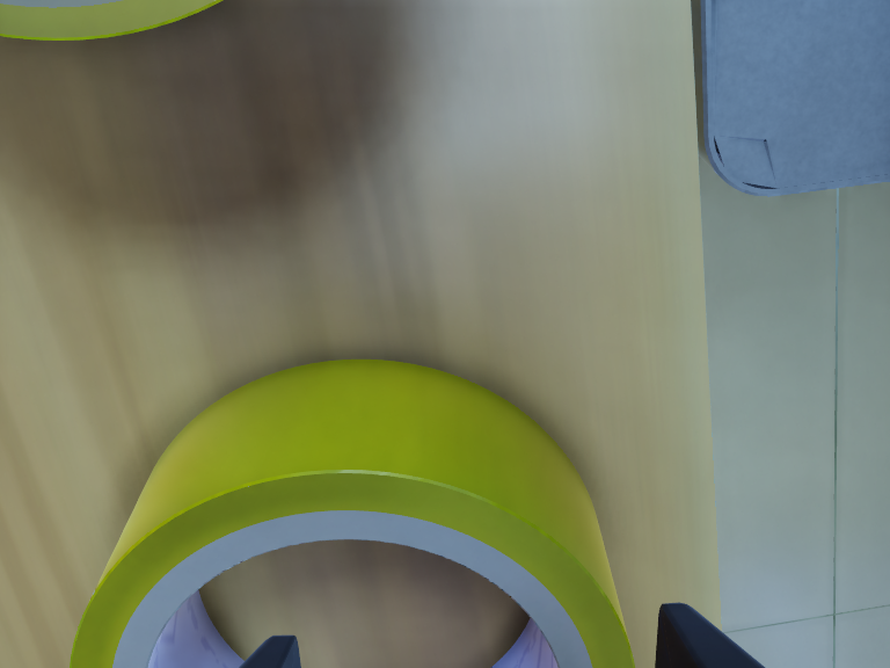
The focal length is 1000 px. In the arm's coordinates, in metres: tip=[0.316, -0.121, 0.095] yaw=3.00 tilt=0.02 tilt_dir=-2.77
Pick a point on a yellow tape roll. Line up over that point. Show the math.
Yellow tape roll: at (269, 483)
Going straight down, the gripper lands at: (458, 330)
Error right in the image ≈ -0.031 m
Error up in the image ≈ -0.007 m
Image right, in the arm's axes = (cos(yaw), sin(yaw)) = (cos(3.00), sin(3.00)) = (-0.990, 0.141)
Image up, in the arm's axes = (-sin(yaw), cos(yaw)) = (-0.141, -0.990)
Move = error right * image right + error up * image up = -0.031 * (-0.990, 0.141) + (-0.007) * (-0.141, -0.990) = (0.032, 0.003) m
New position = tip + move = (0.316, -0.121) + (0.032, 0.003) = (0.348, -0.118) m
Length of the move = sqrt(0.032^2 + 0.003^2) = 0.032 m
Lined up before moving (within 0.02 m)? 0.032 >= 0.02, so no
